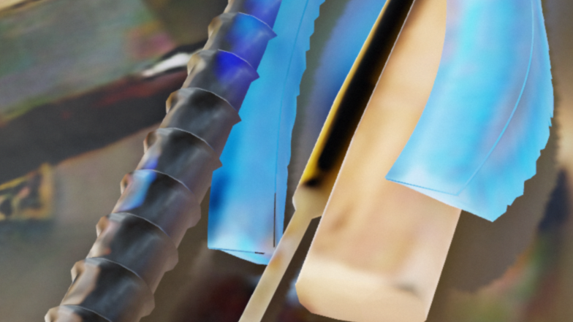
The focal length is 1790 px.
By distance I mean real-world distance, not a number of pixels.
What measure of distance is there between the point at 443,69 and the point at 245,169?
5.8 centimetres

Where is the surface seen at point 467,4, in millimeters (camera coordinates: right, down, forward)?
(47, -40, 461)

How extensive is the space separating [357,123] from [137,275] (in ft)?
0.24

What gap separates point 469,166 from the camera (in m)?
0.41

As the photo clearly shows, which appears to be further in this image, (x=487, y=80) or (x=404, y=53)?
(x=404, y=53)

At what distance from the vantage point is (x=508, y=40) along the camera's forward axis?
0.45 meters

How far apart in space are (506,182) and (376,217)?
3.3 cm

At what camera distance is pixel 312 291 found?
1.405 ft

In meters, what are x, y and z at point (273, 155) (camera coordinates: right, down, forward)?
(-0.003, -0.002, 0.461)

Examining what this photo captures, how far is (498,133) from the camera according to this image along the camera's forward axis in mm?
422

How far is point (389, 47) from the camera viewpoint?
48.1 cm

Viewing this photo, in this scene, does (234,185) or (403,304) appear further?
(234,185)

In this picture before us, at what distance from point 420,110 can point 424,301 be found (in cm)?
5.8

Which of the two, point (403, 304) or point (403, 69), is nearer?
point (403, 304)

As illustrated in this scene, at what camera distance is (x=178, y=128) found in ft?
1.50

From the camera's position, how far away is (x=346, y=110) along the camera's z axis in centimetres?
46.6

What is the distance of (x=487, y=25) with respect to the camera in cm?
45.3

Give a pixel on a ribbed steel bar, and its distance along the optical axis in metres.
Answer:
(223, 71), 0.474 metres
